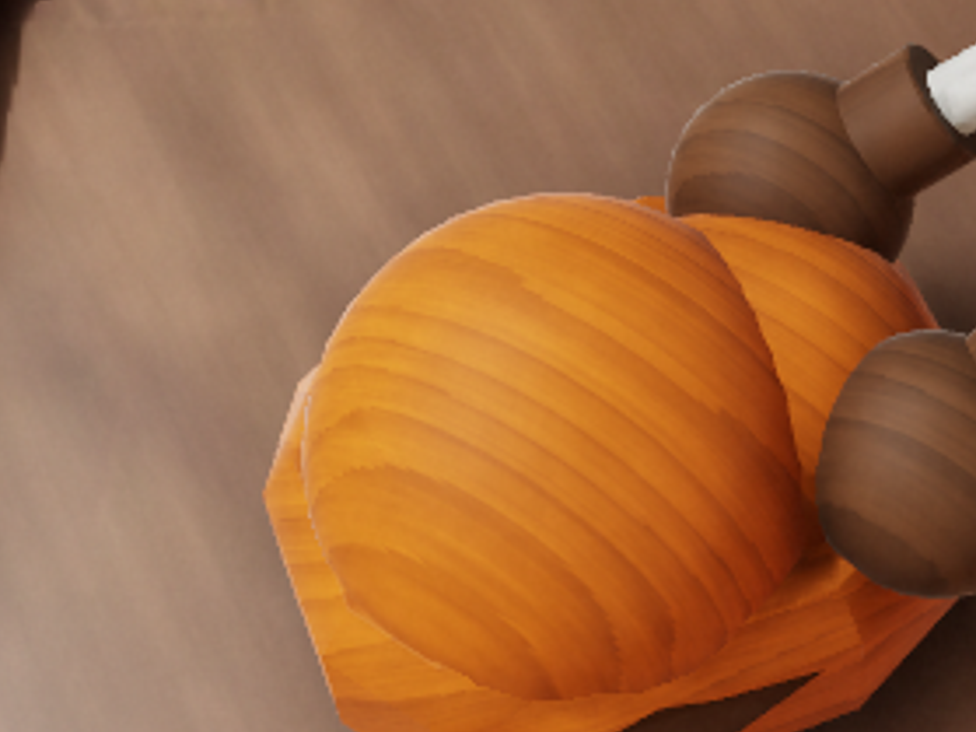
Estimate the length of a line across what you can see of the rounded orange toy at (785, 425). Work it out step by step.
Actual size ≈ 4.4 cm
Opposite edges: (668, 177), (898, 662)
Size in pixels = √((898 - 668)² + (662 - 177)²) = 537 px
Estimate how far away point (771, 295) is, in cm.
21.3
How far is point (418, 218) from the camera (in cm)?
26.4
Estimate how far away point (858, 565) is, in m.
0.211
